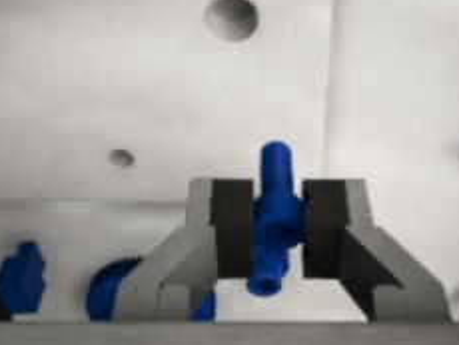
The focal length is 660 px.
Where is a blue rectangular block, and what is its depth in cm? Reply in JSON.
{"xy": [20, 274], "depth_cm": 28.1}
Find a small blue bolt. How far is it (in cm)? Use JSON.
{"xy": [284, 204], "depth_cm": 14.7}
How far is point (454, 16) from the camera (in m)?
0.219
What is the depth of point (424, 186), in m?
0.272
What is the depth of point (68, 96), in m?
0.226
